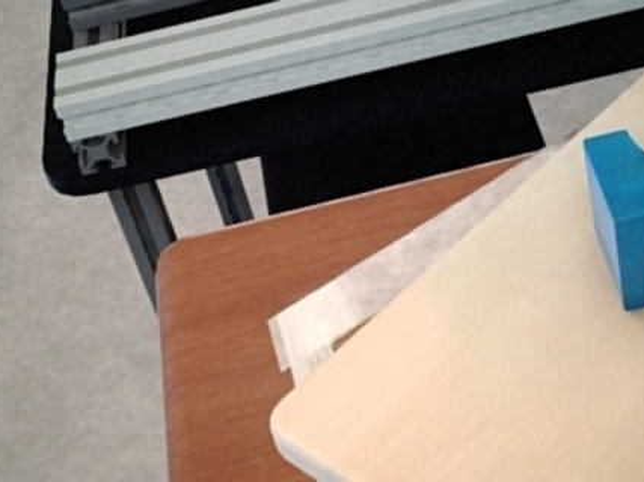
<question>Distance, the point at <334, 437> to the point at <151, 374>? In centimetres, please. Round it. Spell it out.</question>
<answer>one hundred fifteen centimetres</answer>
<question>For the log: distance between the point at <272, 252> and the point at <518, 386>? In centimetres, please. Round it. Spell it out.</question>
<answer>twenty-two centimetres</answer>
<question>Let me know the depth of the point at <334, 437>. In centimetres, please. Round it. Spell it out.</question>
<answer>thirty-four centimetres</answer>
